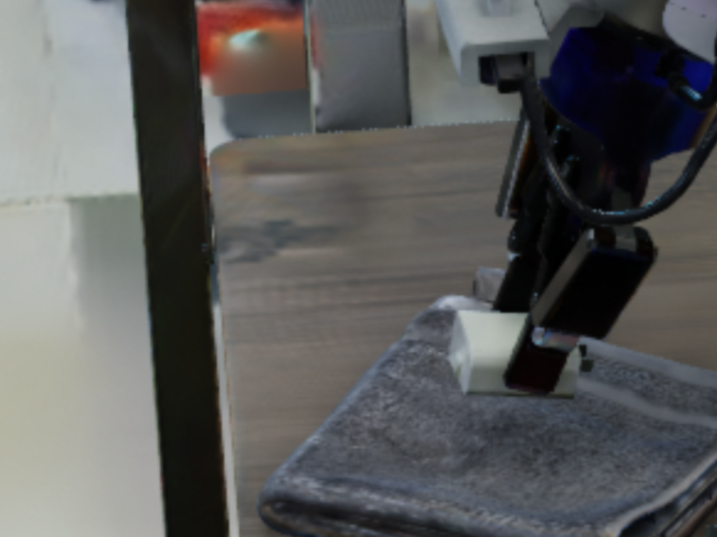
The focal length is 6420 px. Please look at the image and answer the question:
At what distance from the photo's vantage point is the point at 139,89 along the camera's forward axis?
302.1 centimetres

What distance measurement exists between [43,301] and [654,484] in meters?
1.65

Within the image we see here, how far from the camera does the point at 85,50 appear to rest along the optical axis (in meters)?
4.63

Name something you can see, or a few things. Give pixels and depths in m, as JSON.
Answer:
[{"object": "white charger", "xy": [474, 353], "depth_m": 2.703}, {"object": "gray towel", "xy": [555, 503], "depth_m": 2.710}]

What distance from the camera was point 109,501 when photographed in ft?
13.45

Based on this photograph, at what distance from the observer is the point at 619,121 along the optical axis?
8.652ft

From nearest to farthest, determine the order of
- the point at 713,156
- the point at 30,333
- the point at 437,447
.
the point at 437,447
the point at 713,156
the point at 30,333

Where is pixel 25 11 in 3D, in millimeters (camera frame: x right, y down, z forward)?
(-243, -188, 4687)

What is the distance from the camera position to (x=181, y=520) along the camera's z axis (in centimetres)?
300.2

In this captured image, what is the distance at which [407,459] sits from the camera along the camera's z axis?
274.8 cm

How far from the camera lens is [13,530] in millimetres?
4075

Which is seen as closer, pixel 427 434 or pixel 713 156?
pixel 427 434

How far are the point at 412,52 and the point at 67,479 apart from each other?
60.1cm

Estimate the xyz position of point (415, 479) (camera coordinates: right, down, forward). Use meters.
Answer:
(0.024, 0.090, 2.730)

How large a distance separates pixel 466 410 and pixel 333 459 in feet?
0.23

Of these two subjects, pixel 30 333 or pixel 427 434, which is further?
pixel 30 333

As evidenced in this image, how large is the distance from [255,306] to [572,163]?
27.9cm

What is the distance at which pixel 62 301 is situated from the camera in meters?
4.32
